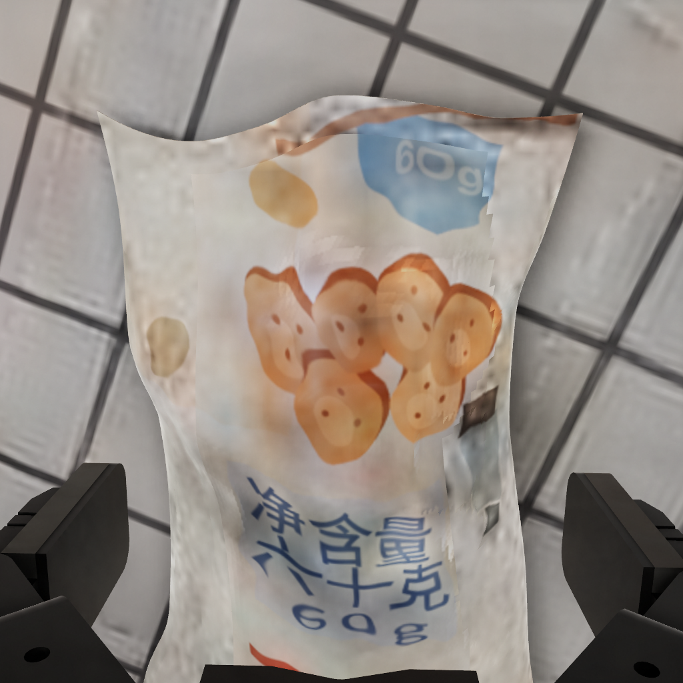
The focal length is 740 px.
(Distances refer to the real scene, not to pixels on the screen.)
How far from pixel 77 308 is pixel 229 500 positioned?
0.228 ft

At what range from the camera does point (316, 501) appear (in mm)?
151

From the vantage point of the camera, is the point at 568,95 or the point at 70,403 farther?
the point at 70,403

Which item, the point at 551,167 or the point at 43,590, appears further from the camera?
the point at 551,167

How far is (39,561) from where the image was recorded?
0.351ft

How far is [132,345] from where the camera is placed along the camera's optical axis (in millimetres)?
176

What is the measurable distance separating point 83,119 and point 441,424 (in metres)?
0.114

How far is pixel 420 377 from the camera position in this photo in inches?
5.84

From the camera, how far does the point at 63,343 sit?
19.7 centimetres

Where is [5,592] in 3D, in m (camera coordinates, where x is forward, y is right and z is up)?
(0.095, -0.043, -0.032)

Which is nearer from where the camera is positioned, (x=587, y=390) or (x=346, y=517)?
(x=346, y=517)

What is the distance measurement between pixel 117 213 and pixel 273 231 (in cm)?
5.2

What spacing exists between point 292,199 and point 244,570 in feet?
0.274

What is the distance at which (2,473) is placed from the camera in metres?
0.209

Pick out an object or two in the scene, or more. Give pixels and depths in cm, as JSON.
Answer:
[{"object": "white snack bag", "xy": [261, 299], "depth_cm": 15.6}]

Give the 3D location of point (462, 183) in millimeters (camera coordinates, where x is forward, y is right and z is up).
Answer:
(153, 25, 33)

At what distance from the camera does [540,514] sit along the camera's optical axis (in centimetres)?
19.2

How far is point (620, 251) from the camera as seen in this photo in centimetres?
17.4
